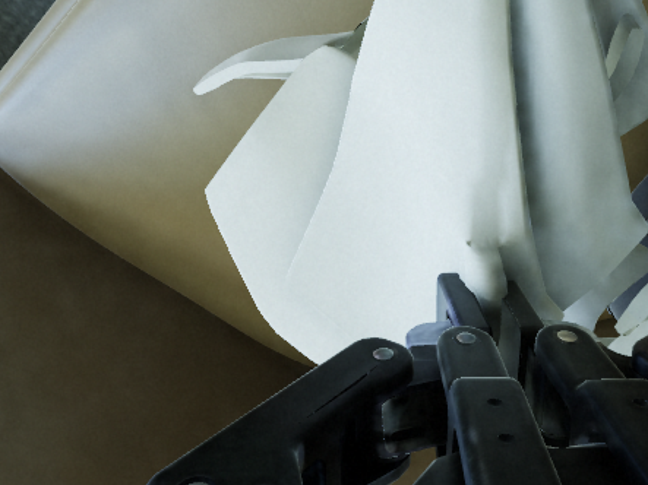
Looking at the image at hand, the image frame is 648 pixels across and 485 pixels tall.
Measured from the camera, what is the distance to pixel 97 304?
61.5cm

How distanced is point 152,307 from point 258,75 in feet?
1.37

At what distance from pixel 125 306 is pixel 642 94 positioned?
0.56 metres

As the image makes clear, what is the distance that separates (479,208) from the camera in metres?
0.16

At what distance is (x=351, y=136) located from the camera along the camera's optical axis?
215 millimetres

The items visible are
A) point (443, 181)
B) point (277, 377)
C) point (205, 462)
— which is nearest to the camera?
point (205, 462)

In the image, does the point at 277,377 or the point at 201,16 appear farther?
the point at 277,377

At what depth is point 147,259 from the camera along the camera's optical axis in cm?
60.5

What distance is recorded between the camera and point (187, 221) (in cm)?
51.7

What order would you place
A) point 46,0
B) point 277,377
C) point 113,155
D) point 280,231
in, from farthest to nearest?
point 46,0 → point 277,377 → point 113,155 → point 280,231

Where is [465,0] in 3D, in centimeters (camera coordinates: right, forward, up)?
(3.7, 15.2, 6.3)

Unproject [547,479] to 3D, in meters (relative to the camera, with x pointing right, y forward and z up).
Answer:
(0.030, 0.078, -0.031)

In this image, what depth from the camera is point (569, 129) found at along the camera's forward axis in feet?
0.49

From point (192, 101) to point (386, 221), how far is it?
10.03 inches

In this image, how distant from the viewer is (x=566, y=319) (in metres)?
0.24

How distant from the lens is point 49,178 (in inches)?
21.62

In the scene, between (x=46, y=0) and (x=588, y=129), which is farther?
(x=46, y=0)

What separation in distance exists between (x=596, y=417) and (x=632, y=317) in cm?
9.8

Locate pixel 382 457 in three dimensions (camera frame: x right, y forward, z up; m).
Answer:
(0.012, 0.122, -0.044)

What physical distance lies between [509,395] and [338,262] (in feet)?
0.43

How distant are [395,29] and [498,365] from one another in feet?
0.35

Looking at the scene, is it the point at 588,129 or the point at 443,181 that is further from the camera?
the point at 443,181

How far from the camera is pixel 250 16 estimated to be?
0.35m
